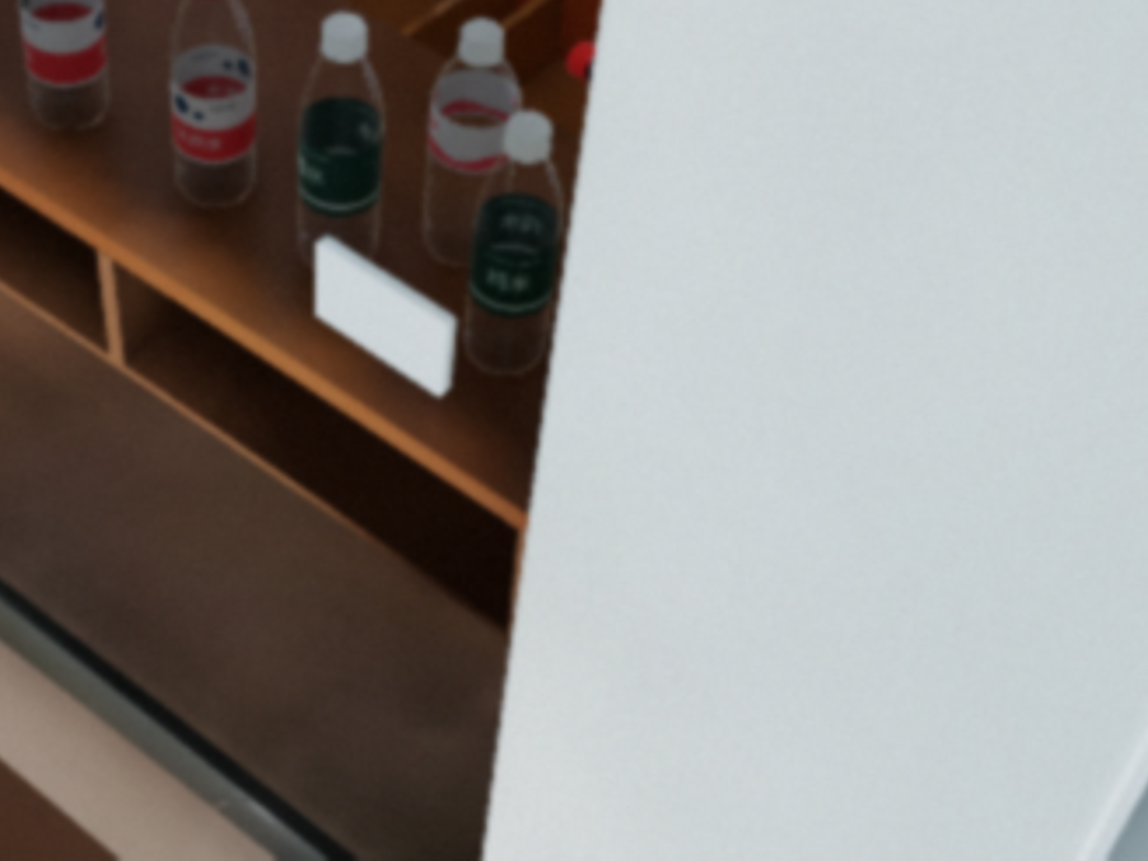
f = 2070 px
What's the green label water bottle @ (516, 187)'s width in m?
0.06 metres
